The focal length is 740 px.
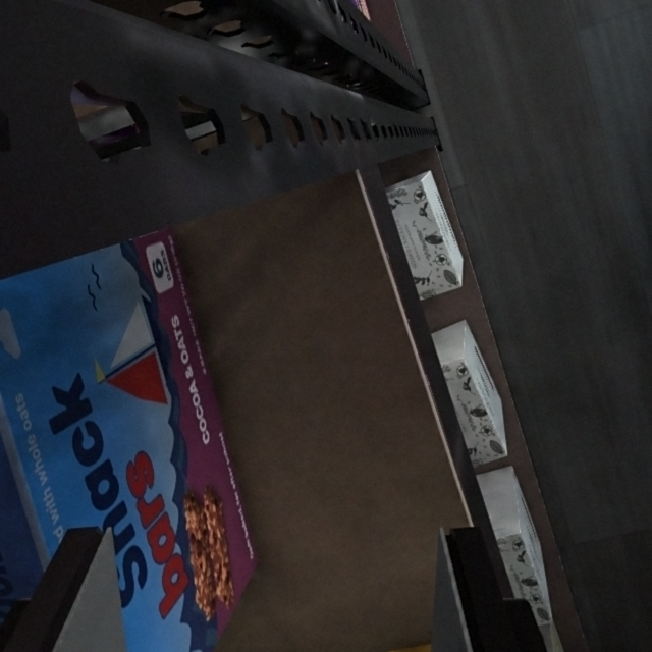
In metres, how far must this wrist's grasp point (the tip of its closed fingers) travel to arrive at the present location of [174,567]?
0.138

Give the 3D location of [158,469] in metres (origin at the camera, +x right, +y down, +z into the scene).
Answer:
(-0.061, 0.052, 0.269)

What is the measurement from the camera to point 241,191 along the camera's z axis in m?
0.147

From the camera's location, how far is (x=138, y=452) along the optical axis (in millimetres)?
256

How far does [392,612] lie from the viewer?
343 mm

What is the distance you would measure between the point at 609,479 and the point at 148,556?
3.101 ft

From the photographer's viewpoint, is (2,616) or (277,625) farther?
(277,625)

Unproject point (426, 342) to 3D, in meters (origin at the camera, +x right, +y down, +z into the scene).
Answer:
(0.048, 0.008, 0.353)

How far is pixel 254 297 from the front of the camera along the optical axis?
1.043 ft

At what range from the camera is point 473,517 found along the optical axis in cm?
34.0

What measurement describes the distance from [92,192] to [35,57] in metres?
0.017

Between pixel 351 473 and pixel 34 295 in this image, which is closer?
pixel 34 295

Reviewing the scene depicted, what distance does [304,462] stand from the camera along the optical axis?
1.091 feet

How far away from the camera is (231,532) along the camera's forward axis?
0.324 meters

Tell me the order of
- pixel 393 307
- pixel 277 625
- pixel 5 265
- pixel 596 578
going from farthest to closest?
pixel 596 578 > pixel 277 625 > pixel 393 307 > pixel 5 265

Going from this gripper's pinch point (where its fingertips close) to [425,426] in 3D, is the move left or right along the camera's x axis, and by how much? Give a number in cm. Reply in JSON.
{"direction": "right", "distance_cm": 5.2}

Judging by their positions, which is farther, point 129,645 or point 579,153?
point 579,153

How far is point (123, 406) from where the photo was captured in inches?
9.93

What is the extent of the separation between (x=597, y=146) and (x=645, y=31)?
0.145 m

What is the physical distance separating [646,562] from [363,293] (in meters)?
0.965

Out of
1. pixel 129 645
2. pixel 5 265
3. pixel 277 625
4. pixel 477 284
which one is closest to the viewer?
pixel 5 265

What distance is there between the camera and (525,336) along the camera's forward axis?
1.035m

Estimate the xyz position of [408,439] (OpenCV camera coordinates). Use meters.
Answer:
(0.035, 0.049, 0.321)

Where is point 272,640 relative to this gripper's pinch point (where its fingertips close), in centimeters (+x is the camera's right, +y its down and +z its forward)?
(-1.7, 10.4, 21.6)

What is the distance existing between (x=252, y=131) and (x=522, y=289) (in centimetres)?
77.9

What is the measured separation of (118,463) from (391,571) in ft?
0.497

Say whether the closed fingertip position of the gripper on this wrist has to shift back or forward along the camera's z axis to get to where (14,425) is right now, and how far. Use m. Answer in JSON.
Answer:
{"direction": "forward", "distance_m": 0.053}
